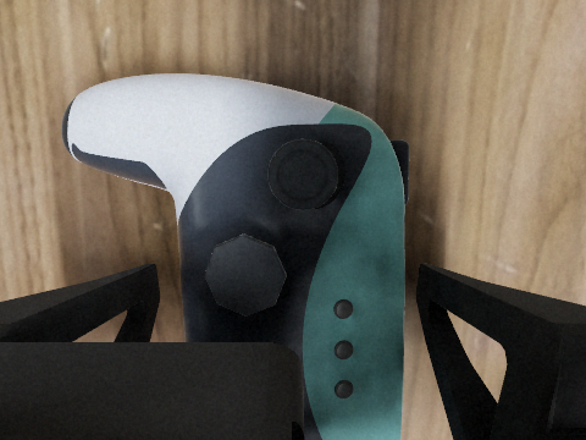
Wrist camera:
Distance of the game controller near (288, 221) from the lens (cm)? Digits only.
12.3
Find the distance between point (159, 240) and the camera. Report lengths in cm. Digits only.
17.1
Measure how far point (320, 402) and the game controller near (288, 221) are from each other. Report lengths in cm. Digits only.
5.3
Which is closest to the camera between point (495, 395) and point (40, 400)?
point (40, 400)
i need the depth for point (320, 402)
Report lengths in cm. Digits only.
13.1
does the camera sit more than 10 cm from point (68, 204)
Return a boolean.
True
